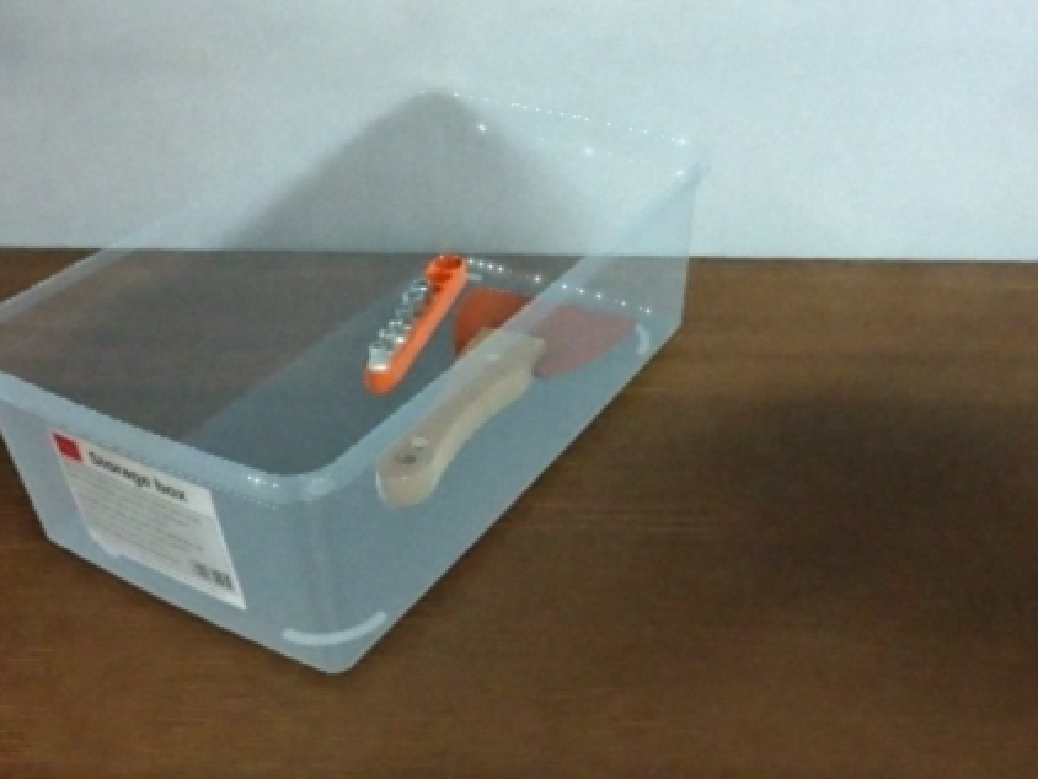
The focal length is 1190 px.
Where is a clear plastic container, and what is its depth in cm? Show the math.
Position in the image: (239, 450)
Endpoints: (64, 545), (693, 207)
Apparent size = sqrt((693 - 64)^2 + (545 - 207)^2) = 714 px
Physical size: about 31.4 cm
Distance from the camera = focal length * physical size / apparent size = 1190 * 31.4 / 714 = 52.3 cm
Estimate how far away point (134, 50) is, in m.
0.65
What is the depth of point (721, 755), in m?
0.41
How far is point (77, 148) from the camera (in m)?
0.68
